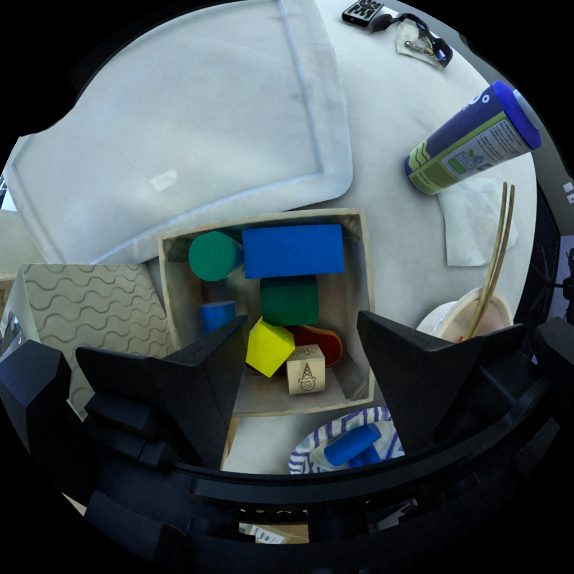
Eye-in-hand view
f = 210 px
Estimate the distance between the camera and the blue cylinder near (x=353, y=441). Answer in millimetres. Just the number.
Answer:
167
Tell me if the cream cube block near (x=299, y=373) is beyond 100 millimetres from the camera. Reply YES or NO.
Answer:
YES
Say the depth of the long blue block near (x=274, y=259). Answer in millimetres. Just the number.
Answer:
121
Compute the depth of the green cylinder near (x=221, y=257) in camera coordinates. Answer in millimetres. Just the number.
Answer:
117
